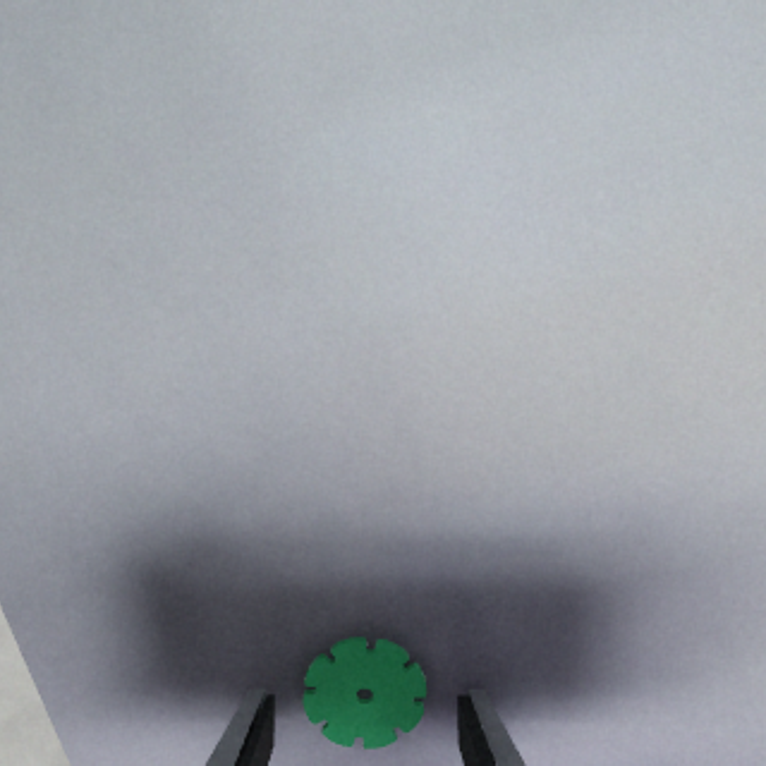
width of the green snowflake block? Roughly is fine.

0.03 m

